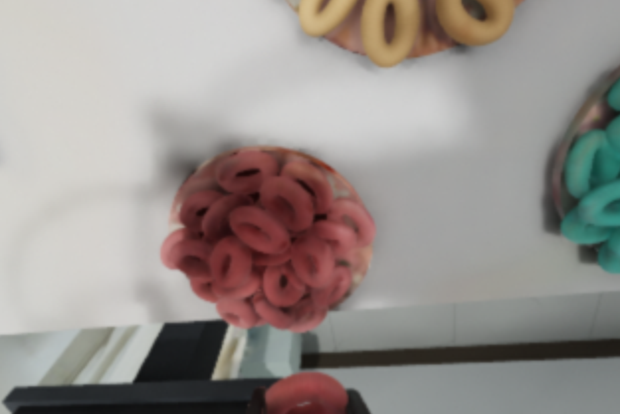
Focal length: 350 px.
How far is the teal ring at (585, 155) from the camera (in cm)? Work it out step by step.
Physical size ≈ 1.9 cm
Edges: (574, 143), (603, 184)
Apparent size = √((603 - 574)² + (184 - 143)²) = 50 px
Depth = focal length · physical size / apparent size = 350 · 1.9 / 50 = 13.3 cm
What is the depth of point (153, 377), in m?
0.27
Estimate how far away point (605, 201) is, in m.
0.12
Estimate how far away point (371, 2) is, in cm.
11.1
